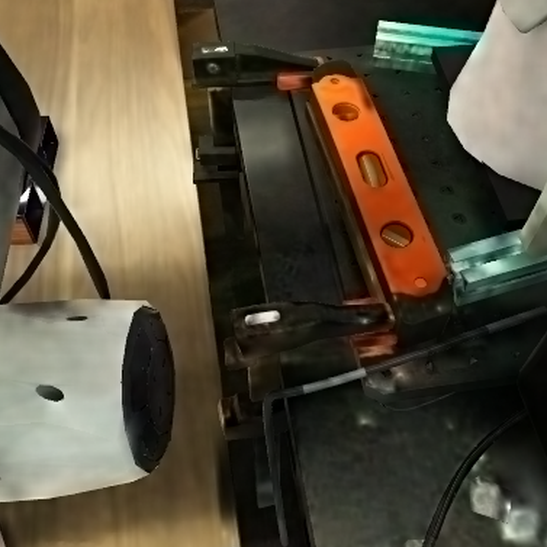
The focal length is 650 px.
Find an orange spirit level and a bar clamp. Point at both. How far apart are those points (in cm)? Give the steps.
Orange spirit level: pixel (351, 144), depth: about 42.8 cm
Bar clamp: pixel (317, 319), depth: about 34.9 cm
Difference across the image: about 11.2 cm
Depth difference = 42.8 - 34.9 = 7.9 cm
Straight-line distance = sqrt(difference across the image^2 + depth difference^2) = sqrt(11.2^2 + 7.9^2) = 13.7 cm
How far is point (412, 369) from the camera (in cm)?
36.6
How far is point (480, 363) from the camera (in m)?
0.369
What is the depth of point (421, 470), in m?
0.345
